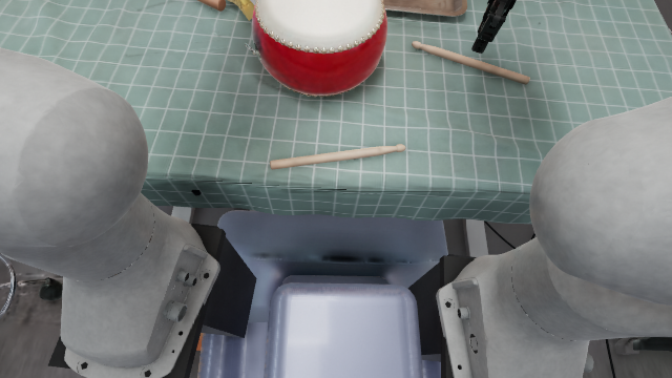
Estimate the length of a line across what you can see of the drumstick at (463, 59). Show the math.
Real span: about 23.8 cm
Edge pixels: (411, 43), (529, 81)
Apparent span = sqrt((529 - 411)^2 + (81 - 43)^2) = 124 px
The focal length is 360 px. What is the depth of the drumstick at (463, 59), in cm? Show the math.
Depth = focal length * real span / apparent span = 360 * 23.8 / 124 = 69.1 cm
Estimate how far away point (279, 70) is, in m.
0.613
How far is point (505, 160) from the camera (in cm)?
62.5
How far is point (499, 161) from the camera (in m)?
0.625
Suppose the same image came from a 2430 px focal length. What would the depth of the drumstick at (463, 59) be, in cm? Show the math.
Depth = focal length * real span / apparent span = 2430 * 23.8 / 124 = 466.4 cm
